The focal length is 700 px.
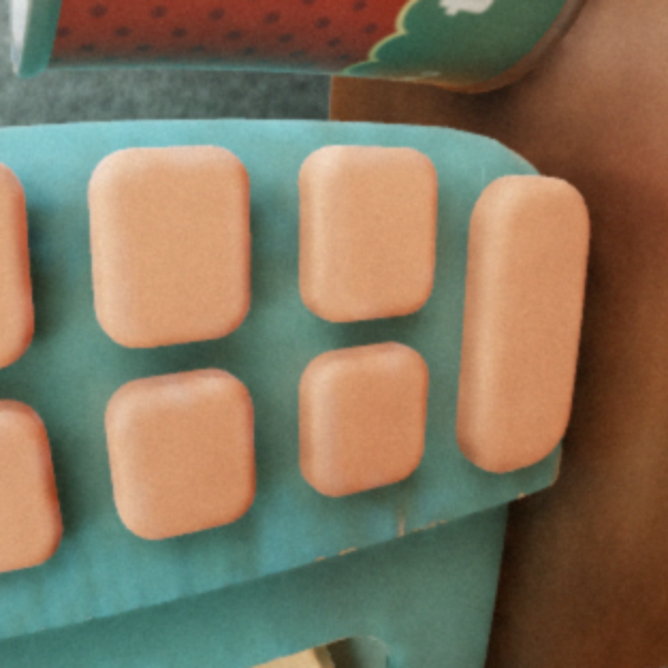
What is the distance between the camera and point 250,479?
0.08m

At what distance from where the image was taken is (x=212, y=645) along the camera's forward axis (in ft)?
0.34

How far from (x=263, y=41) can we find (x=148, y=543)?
2.70 inches

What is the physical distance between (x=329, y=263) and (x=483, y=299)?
0.02 m

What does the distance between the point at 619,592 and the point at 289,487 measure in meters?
0.07

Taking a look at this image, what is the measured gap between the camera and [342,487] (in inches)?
3.29

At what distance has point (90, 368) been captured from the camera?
2.72 inches

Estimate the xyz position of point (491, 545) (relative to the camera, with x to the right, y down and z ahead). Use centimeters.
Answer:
(3.1, 4.1, 13.1)

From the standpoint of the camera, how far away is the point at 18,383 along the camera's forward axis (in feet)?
0.21

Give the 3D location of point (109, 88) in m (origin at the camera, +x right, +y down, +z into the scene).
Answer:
(-0.054, -0.059, 0.156)

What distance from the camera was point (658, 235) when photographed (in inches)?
3.83

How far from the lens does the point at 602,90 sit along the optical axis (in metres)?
0.10

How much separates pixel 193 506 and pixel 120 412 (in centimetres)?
1.4

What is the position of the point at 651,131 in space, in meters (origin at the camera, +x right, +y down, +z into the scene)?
(0.047, -0.031, 0.095)

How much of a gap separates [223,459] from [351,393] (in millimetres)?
17

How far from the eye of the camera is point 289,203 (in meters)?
0.08

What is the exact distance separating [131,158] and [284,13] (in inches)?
1.55

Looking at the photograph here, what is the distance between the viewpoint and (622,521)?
0.356 feet
